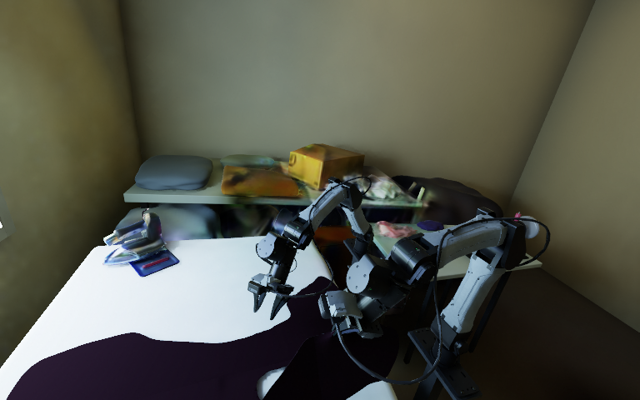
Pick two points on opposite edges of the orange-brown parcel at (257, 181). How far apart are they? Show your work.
Real size: about 48.1 cm
Opposite edges: (222, 179), (297, 185)
Apparent size = sqrt((297 - 222)^2 + (185 - 179)^2) = 75 px
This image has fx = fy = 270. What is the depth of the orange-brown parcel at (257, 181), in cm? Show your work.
Depth = focal length * real size / apparent size = 270 * 48.1 / 75 = 173.2 cm
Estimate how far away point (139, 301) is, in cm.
84.9
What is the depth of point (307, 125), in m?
2.40
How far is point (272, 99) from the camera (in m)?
2.25
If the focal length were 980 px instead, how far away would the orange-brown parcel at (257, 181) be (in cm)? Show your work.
Depth = focal length * real size / apparent size = 980 * 48.1 / 75 = 628.5 cm
